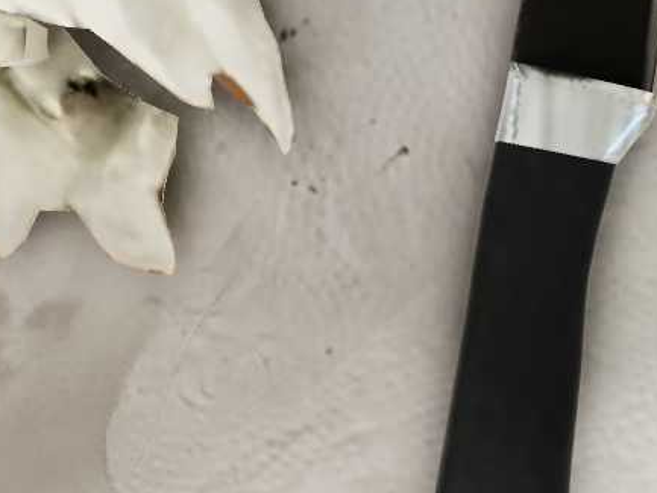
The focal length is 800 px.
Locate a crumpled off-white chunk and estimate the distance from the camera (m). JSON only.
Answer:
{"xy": [37, 149], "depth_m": 0.128}

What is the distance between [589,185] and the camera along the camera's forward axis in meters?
0.123

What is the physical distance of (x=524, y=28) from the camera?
12.5cm

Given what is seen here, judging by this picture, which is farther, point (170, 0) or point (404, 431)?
point (404, 431)

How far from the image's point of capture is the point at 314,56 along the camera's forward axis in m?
0.132

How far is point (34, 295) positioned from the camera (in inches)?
5.52

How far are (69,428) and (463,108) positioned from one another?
88mm

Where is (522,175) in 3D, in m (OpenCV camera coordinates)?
(0.030, -0.011, 0.123)

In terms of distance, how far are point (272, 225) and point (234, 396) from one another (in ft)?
0.100

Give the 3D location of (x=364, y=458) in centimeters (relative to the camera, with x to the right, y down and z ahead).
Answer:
(0.6, 3.7, 13.6)

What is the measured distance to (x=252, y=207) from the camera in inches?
5.31

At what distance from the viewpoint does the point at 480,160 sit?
132mm

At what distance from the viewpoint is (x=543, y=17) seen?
125mm

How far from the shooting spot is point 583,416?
0.442 feet

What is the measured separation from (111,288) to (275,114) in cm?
4.4

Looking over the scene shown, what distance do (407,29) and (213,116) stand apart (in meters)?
0.035

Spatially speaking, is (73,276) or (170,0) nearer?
(170,0)
